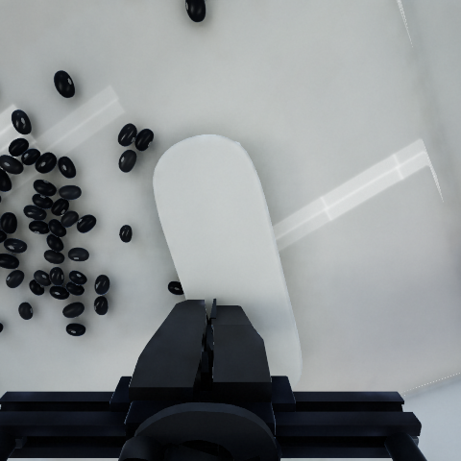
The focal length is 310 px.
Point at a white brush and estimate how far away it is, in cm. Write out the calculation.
Location: (231, 215)
Edges: (179, 279), (278, 252)
Size in the image = √((278 - 179)² + (279 - 252)²) = 103 px
Physical size ≈ 3.5 cm
Depth = focal length × physical size / size in the image = 310 × 3.5 / 103 = 10.5 cm
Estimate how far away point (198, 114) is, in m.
0.12
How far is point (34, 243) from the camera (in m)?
0.13
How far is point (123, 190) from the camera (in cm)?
12.5
